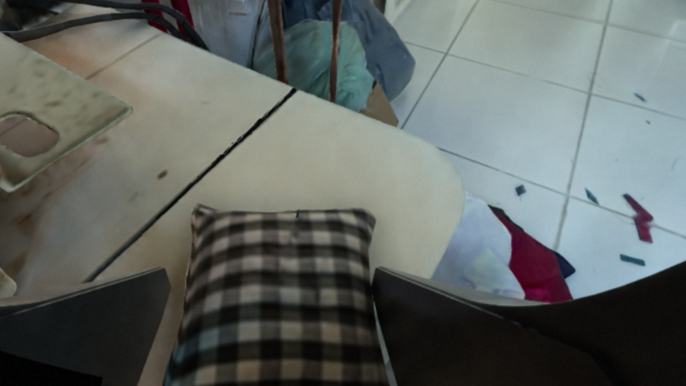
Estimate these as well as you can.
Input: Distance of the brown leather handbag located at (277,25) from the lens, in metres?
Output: about 0.381 m
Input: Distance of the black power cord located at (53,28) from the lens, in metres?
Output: about 0.242 m
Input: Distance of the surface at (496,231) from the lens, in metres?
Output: about 0.589 m
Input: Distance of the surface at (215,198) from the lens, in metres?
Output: about 0.184 m
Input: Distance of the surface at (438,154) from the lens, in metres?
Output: about 0.219 m
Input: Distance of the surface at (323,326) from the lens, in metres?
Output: about 0.115 m
